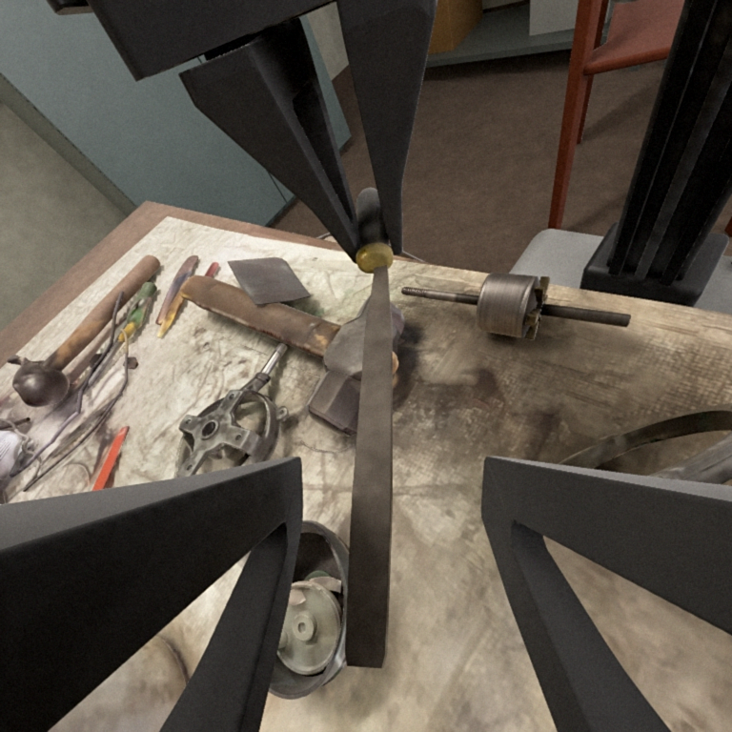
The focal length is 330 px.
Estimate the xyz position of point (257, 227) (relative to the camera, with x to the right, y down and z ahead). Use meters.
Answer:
(-0.153, -0.196, 0.471)

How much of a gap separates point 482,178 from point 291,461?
4.648ft

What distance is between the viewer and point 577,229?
95.5cm

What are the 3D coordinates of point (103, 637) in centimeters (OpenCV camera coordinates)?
(-1.6, 1.6, 2.0)

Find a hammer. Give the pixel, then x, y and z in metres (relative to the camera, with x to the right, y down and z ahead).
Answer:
[341, 358], at (-0.018, -0.005, 0.243)

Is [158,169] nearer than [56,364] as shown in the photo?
No

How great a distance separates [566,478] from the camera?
1.70 inches

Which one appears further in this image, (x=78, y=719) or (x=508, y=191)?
(x=508, y=191)

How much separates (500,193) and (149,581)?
1355mm

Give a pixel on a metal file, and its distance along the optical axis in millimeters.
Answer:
[369,648], 60 millimeters

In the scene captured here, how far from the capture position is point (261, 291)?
334mm

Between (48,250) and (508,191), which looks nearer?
(508,191)

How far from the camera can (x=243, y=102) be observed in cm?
8.1

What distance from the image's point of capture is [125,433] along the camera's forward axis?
0.345m

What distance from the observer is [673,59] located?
330 mm

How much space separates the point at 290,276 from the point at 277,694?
33.0cm

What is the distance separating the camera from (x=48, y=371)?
1.272 feet

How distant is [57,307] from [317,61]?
146.9cm

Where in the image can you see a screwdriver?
[140,314]

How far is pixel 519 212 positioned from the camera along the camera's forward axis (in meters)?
1.067

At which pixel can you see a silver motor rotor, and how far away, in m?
(506, 292), 0.218 m
